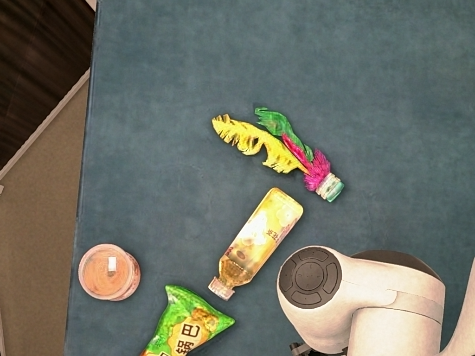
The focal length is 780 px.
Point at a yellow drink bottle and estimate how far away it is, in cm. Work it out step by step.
Position in the image: (250, 238)
Opposite edges: (242, 229), (272, 252)
Span in pixels = √((272 - 242)² + (252 - 229)²) = 38 px
Real span ≈ 6.1 cm
Distance = focal length × real span / span in pixels = 780 × 6.1 / 38 = 125.2 cm
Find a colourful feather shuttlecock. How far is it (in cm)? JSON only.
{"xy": [276, 154], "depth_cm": 126.4}
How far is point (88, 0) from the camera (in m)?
1.834
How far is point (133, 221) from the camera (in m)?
1.296
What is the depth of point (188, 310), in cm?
122.9
